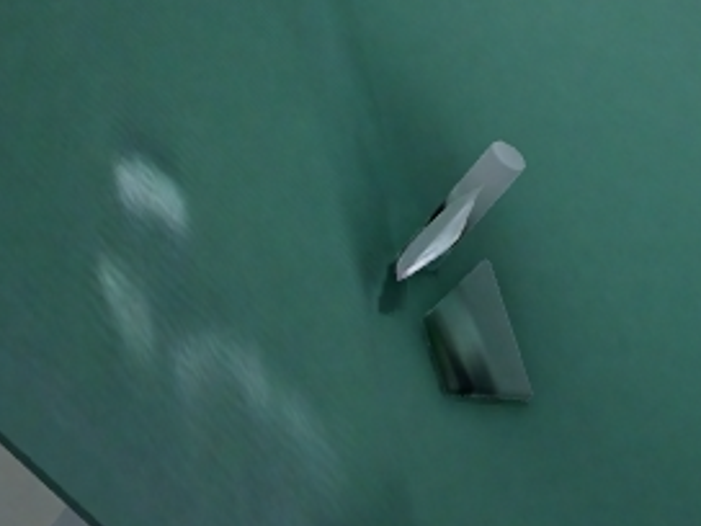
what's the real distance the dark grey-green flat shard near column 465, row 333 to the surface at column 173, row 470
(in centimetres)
14.8 cm.

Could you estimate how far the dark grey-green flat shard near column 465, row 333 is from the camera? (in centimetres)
48.0 cm.

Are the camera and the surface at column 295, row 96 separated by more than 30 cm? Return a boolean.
True

